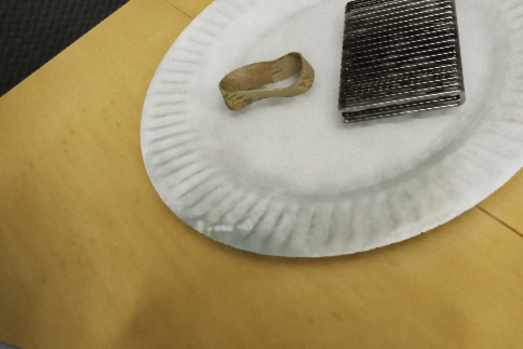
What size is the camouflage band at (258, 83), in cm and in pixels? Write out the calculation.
Physical size ≈ 5.0 cm
Endpoints: (221, 94), (313, 68)
Apparent size = √((313 − 221)² + (94 − 68)²) = 96 px
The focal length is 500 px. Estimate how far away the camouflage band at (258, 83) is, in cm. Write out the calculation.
Distance from the camera = focal length × physical size / apparent size = 500 × 5.0 / 96 = 26.0 cm
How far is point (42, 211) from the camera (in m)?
0.28
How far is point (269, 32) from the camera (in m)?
0.31
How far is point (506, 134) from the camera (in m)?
0.21
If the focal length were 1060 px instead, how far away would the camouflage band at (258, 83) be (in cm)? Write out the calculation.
Distance from the camera = focal length × physical size / apparent size = 1060 × 5.0 / 96 = 55.2 cm
